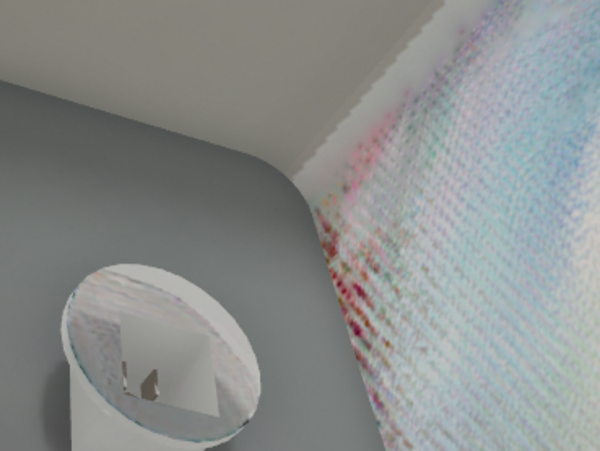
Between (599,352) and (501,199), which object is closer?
(599,352)

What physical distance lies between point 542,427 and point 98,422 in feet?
0.263

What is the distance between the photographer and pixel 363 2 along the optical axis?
0.896ft

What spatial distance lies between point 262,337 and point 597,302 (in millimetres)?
69

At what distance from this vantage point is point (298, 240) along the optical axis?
10.98 inches

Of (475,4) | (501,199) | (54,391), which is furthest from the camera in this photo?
(475,4)

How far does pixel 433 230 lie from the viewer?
0.257 meters

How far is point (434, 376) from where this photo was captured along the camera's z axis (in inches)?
9.60

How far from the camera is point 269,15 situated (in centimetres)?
26.7

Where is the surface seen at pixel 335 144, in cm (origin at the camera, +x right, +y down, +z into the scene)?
(0.8, -1.9, 28.8)

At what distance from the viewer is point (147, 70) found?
26.7 centimetres

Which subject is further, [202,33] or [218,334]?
[202,33]

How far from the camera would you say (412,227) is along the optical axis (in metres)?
0.262

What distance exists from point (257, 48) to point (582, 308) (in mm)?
96

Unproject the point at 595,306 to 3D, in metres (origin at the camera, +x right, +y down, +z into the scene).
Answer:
(0.054, 0.015, 0.220)

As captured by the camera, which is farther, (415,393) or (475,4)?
(475,4)

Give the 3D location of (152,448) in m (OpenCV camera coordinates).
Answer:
(-0.025, 0.037, 0.205)

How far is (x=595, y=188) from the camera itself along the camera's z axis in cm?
22.9

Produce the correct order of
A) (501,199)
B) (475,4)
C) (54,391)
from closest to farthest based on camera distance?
(54,391) → (501,199) → (475,4)

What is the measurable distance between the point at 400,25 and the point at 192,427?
0.118m

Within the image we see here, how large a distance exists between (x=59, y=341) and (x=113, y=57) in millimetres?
71

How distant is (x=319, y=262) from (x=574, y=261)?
2.72 inches

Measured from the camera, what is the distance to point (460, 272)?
0.248 meters
